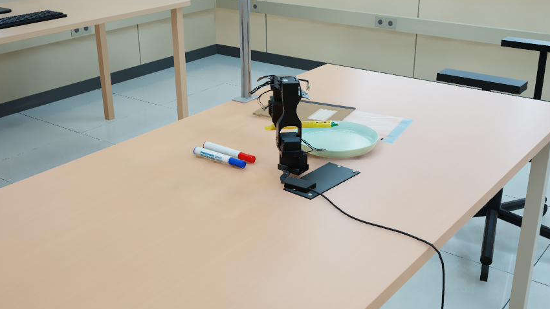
Input: What's the camera's distance to the spot at 243,247? Tell me briefly.
Output: The spot at 243,247 has a depth from the camera of 40.2 inches.
Input: camera to the spot at 342,234 distance pls
Tell me briefly.
Output: From the viewpoint of this photo, the spot at 342,234 is 41.6 inches away.
Input: distance from camera to the spot at 258,214? Tell me briefly.
Output: The distance from the camera to the spot at 258,214 is 44.2 inches.
Input: What's the distance between the spot at 239,229 and the spot at 391,200? Tell me briefly.
Output: The distance separating the spot at 239,229 and the spot at 391,200 is roughly 11.2 inches.
